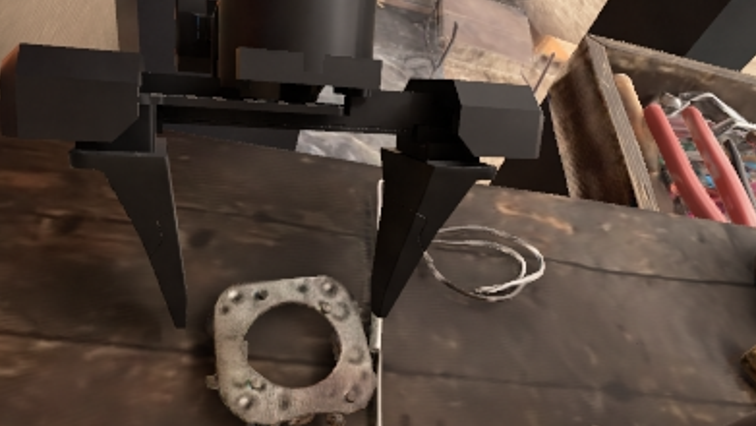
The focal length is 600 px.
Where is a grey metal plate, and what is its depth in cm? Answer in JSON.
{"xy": [267, 295], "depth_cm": 25.0}
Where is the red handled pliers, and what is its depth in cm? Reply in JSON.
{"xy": [745, 210], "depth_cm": 47.6}
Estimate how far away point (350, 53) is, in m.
0.206
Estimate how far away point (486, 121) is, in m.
0.221
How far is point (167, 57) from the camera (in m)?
0.445
